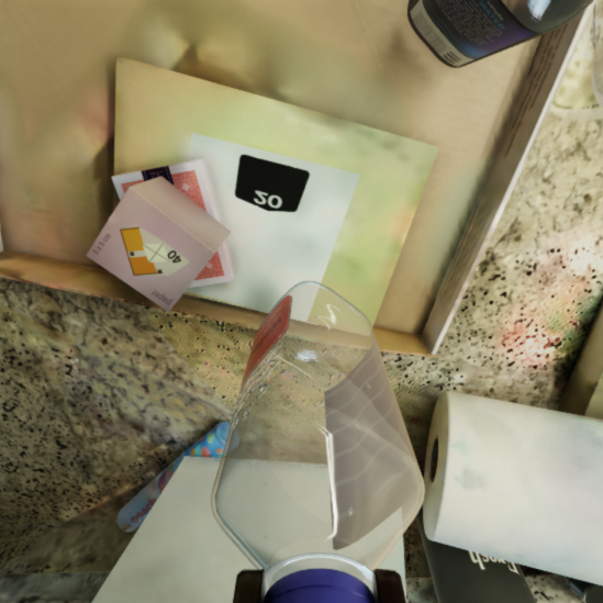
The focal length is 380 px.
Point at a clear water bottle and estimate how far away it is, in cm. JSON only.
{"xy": [313, 469], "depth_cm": 10.7}
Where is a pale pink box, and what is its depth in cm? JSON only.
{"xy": [134, 244], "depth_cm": 23.8}
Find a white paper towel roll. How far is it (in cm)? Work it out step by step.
Position in the image: (497, 475)
Endpoints: (570, 577), (599, 418)
Size in the image = sqrt((599 - 570)^2 + (577 - 418)^2) = 162 px
Real size: about 12.7 cm
Distance = focal length * real size / size in the image = 380 * 12.7 / 162 = 29.8 cm
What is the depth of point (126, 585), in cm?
29.7
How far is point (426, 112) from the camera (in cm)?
28.9
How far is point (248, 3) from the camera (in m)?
0.261
